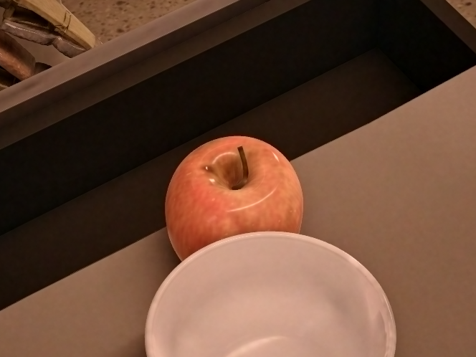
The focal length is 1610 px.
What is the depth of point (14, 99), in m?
1.20
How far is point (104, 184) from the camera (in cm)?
128.8
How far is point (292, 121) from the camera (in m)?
1.33
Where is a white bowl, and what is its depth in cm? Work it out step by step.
Location: (251, 318)
Edges: (146, 322), (394, 322)
Size in the image = 394 − 146 = 248 px
True size ≈ 12.9 cm
Distance from the camera = focal length × true size ÷ size in the image = 1610 × 12.9 ÷ 248 = 83.7 cm
